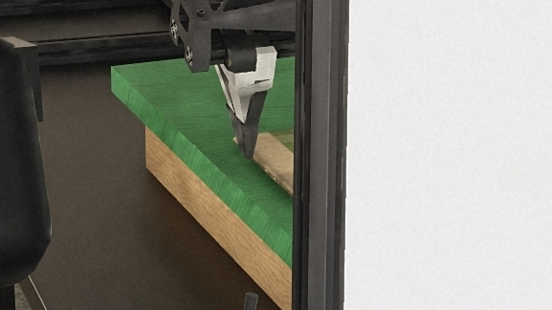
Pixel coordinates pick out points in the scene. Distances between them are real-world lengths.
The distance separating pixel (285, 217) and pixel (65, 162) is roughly 35 cm.
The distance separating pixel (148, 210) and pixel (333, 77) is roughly 69 cm.
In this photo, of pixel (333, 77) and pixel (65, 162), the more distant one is pixel (65, 162).
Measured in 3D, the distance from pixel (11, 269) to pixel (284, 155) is 59 cm.
